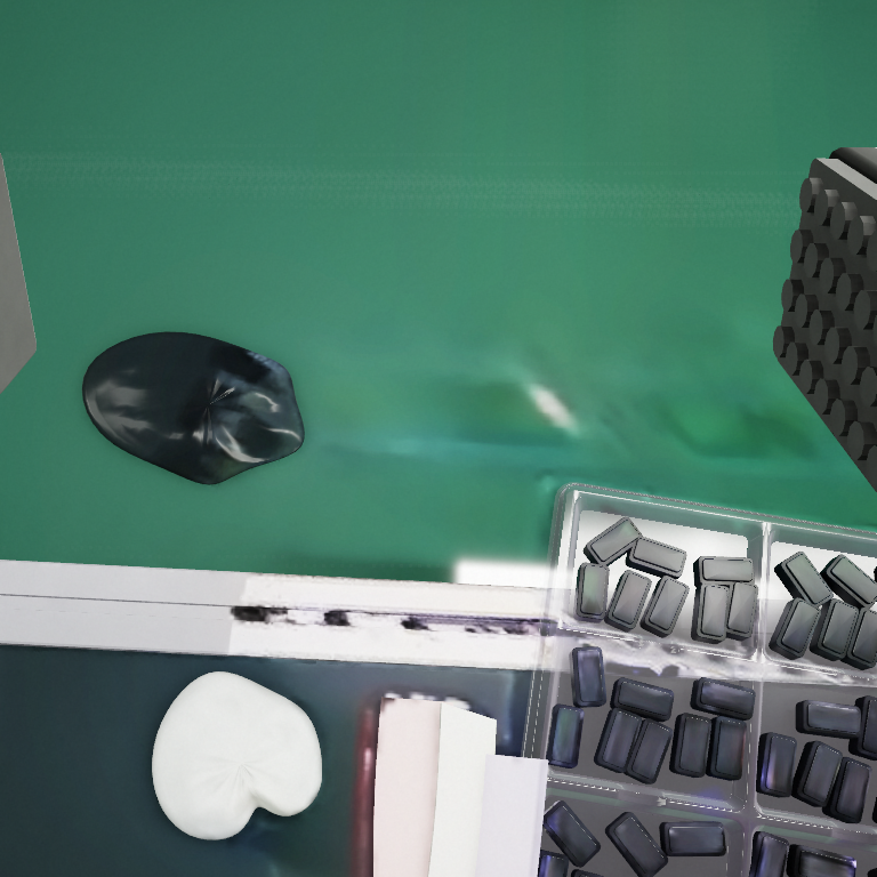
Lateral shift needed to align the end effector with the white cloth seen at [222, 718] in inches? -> 3.7 left
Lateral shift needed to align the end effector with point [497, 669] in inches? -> 1.4 right
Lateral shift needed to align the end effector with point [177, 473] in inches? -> 5.0 left
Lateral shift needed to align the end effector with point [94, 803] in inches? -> 6.0 left
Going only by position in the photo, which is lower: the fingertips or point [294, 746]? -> point [294, 746]
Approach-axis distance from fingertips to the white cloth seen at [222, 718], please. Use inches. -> 9.8
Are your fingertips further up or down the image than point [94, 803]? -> up
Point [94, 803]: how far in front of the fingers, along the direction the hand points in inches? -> 9.1
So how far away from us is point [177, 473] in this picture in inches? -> 20.8
